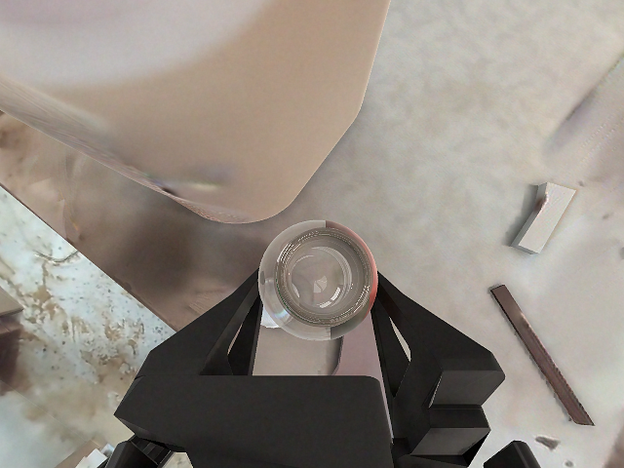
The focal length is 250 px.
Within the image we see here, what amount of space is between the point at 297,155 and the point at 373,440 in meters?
0.20

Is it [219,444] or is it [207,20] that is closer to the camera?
[219,444]

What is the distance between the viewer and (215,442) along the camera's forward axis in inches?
2.44

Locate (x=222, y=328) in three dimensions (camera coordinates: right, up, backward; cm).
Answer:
(-3.1, -3.3, -8.9)

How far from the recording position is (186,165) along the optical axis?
0.504 feet

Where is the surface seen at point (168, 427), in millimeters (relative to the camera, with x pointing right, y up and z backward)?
(-36, -49, -64)

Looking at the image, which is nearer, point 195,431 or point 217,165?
point 195,431

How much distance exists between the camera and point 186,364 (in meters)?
0.07

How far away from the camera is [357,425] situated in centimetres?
6.1

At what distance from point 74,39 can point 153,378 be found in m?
0.10

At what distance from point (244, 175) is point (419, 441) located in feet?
0.57

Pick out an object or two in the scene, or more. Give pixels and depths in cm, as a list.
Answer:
- white angular block (540, 216): 30.3 cm
- dark reddish-brown flat bar (517, 324): 29.1 cm
- clear plastic bottle (303, 276): 25.1 cm

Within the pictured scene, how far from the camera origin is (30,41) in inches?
2.80

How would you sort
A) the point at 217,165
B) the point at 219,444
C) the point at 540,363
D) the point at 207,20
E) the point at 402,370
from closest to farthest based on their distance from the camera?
the point at 219,444 < the point at 207,20 < the point at 402,370 < the point at 217,165 < the point at 540,363

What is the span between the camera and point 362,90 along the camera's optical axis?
27.1 centimetres

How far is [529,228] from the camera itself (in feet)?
0.99

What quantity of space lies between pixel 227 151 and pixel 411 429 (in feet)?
0.54

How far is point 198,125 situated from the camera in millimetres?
122
